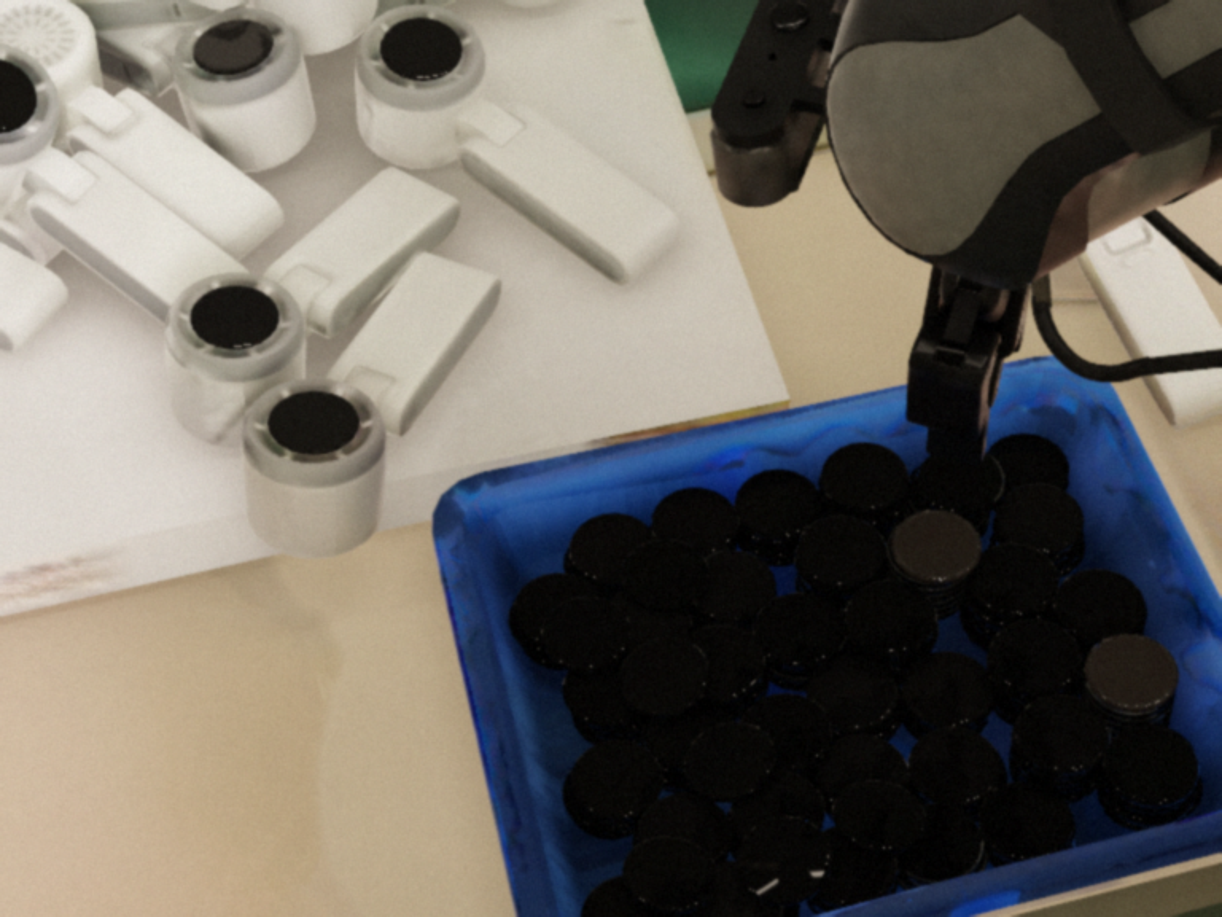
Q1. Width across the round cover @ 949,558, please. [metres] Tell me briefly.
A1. The span of the round cover @ 949,558 from edge to edge is 0.04 m.

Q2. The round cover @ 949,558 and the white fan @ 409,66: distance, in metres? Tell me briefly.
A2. The round cover @ 949,558 and the white fan @ 409,66 sit about 0.33 m from each other.

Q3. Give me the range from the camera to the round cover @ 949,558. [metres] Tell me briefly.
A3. The range from the camera to the round cover @ 949,558 is 1.24 m.

